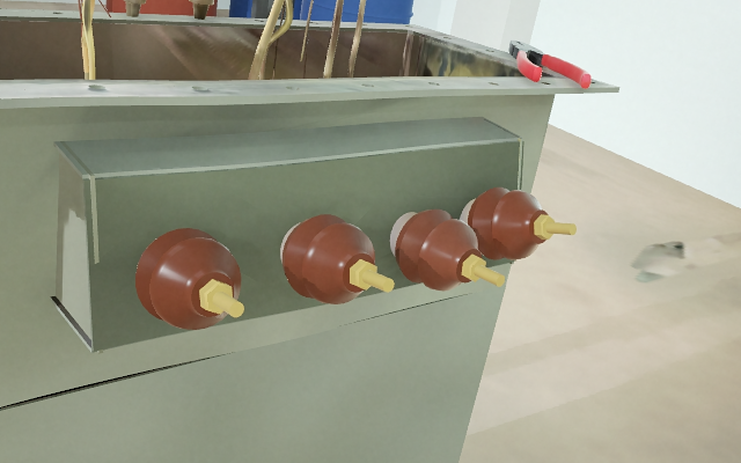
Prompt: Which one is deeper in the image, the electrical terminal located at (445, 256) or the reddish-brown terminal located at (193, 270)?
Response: It would be the electrical terminal.

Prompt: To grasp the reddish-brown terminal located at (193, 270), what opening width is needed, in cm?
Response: Somewhere near 7.0 centimeters.

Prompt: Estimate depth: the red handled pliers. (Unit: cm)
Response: The camera is 92.0 centimeters from the red handled pliers.

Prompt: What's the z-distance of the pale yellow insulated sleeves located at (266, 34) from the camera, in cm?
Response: Roughly 90.2 centimeters from the viewpoint.

